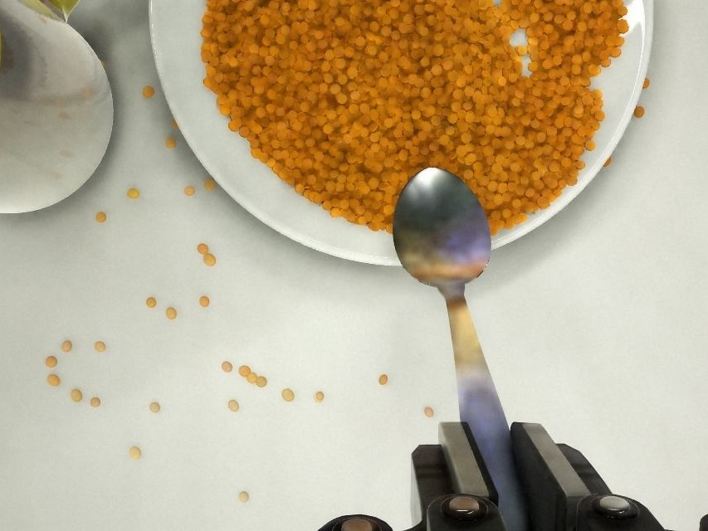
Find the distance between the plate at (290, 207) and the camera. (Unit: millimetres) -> Approx. 265 millimetres.
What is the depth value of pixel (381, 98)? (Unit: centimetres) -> Approx. 27.0 centimetres.
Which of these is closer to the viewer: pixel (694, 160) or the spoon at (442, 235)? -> The spoon at (442, 235).
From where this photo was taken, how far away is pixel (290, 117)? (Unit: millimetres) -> Approx. 269 millimetres.
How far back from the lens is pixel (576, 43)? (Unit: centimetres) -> Approx. 26.9 centimetres.
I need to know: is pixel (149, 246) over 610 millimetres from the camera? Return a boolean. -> False
